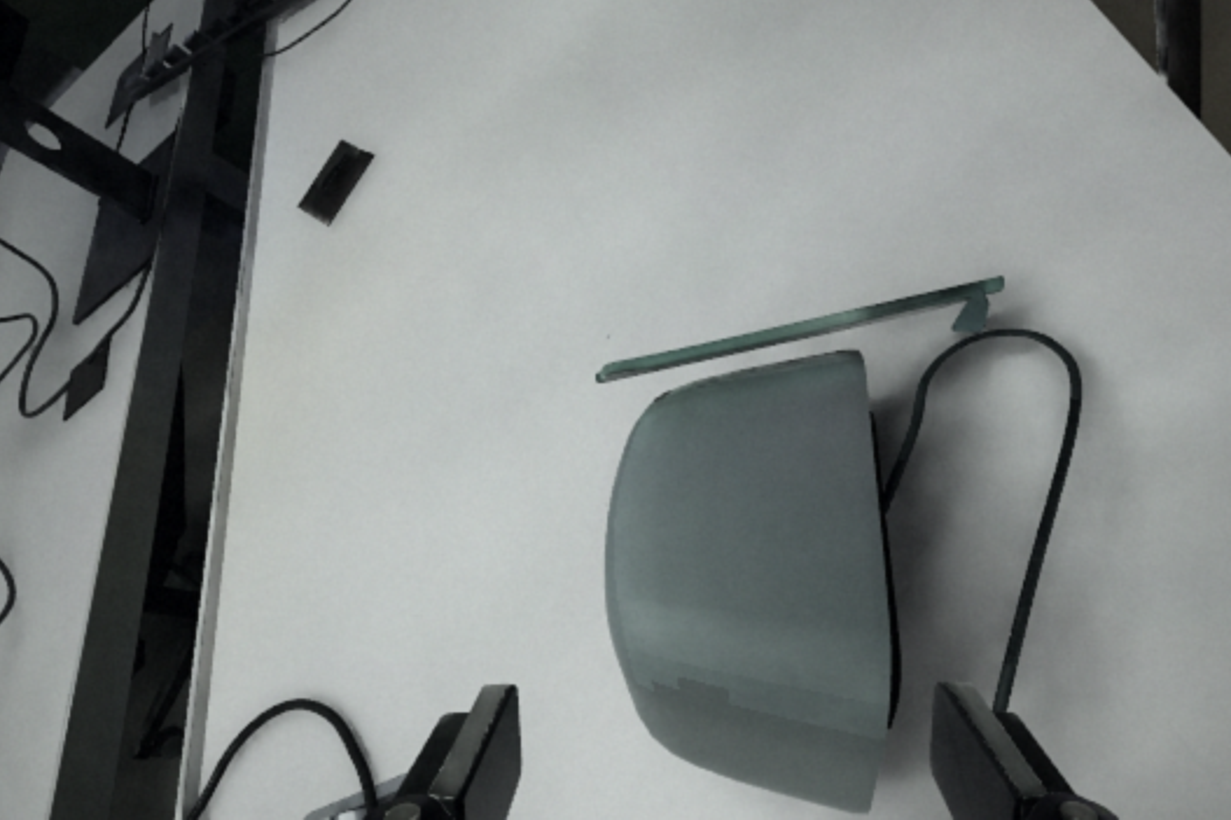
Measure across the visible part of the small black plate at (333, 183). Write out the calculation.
Actual span: about 7.6 cm
Edges: (312, 217), (357, 148)
Span in the image = sqrt((357 - 312)^2 + (217 - 148)^2) = 82 px
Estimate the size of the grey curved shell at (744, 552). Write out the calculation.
Actual span: about 14.7 cm
Edges: (724, 373), (771, 791)
Span in the image = sqrt((771 - 724)^2 + (791 - 373)^2) = 421 px
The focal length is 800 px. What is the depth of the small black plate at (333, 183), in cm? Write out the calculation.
Distance = focal length * actual span / span in the image = 800 * 7.6 / 82 = 74.1 cm
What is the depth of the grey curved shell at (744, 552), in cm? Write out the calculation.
Distance = focal length * actual span / span in the image = 800 * 14.7 / 421 = 27.9 cm
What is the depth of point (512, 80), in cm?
65.5
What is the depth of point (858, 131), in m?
0.442
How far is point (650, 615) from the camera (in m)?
0.246
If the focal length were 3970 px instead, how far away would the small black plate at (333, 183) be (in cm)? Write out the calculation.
Distance = focal length * actual span / span in the image = 3970 * 7.6 / 82 = 368.0 cm
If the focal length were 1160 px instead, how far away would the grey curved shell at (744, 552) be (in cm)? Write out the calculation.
Distance = focal length * actual span / span in the image = 1160 * 14.7 / 421 = 40.5 cm
